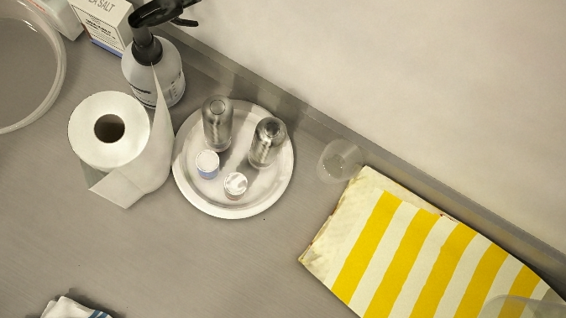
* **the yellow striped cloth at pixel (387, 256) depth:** 999 mm.
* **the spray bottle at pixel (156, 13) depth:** 726 mm.
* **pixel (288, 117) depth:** 1003 mm.
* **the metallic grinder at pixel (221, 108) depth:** 795 mm.
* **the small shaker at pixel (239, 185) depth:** 908 mm.
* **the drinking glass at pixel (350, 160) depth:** 974 mm.
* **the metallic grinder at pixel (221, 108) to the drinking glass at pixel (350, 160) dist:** 294 mm.
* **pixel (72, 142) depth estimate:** 700 mm.
